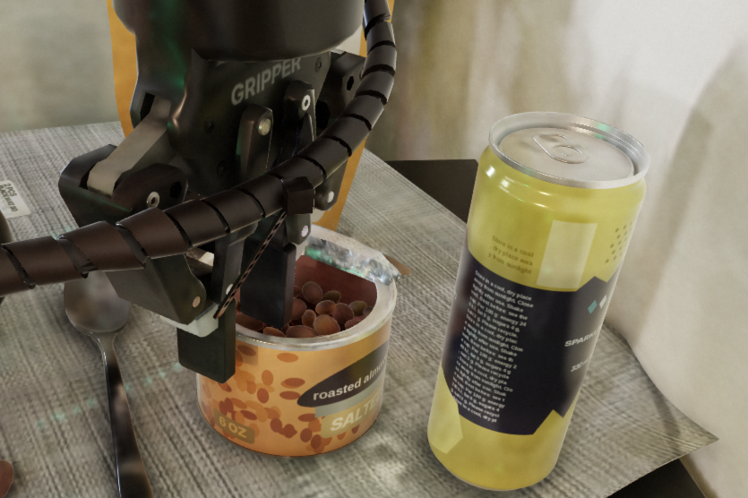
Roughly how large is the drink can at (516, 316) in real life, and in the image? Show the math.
Real span ≈ 14.9 cm
Edge pixels: (462, 480), (582, 116)
Span in the image = √((582 - 462)² + (480 - 116)²) = 383 px
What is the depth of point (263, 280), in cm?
33.6
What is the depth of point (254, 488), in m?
0.350
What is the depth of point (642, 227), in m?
0.423
